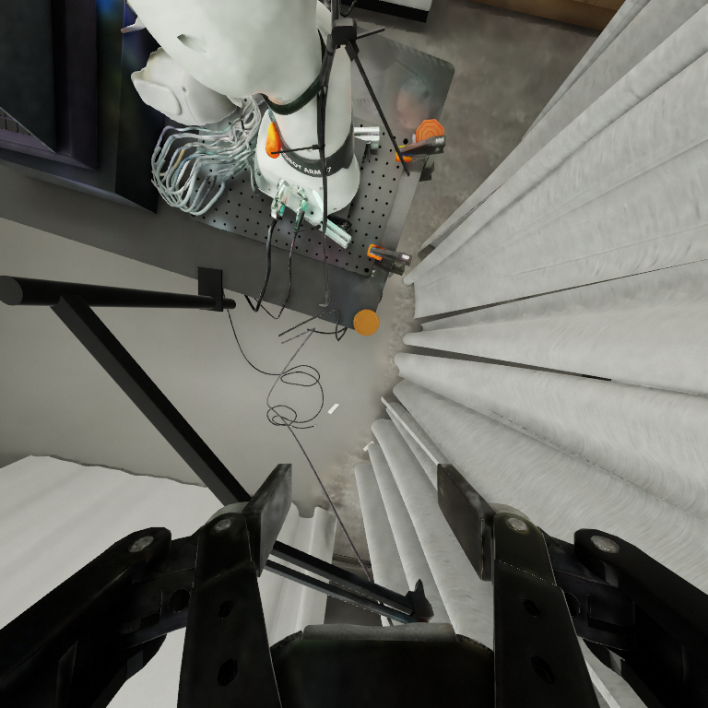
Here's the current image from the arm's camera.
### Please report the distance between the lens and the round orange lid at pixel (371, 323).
21.8 inches

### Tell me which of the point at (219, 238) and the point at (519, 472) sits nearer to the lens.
the point at (519, 472)

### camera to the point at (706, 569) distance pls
9.5 inches

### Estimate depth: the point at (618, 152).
14.0 inches

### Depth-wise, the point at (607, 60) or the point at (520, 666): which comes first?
the point at (520, 666)

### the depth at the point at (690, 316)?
10.9 inches

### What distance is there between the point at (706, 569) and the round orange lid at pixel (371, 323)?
22.7 inches

